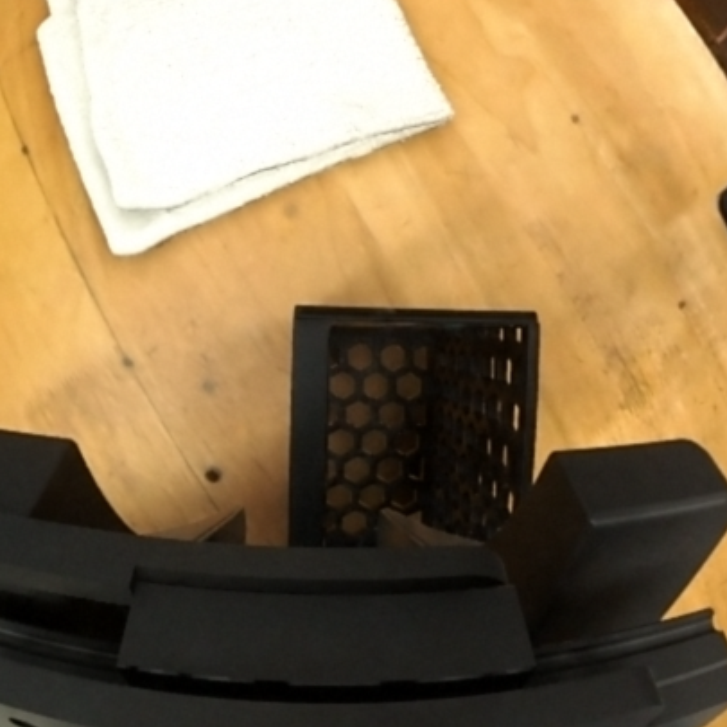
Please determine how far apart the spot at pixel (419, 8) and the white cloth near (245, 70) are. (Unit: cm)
roughly 12 centimeters
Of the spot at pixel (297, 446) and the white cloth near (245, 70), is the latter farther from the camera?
Yes.
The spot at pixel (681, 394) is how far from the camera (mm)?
Close to 329 millimeters.
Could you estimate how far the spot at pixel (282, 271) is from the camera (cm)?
The camera is 30 centimeters from the spot at pixel (282, 271).
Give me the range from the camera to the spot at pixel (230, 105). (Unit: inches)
Around 11 inches.
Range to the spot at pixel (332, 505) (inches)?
The spot at pixel (332, 505) sits about 12 inches away.
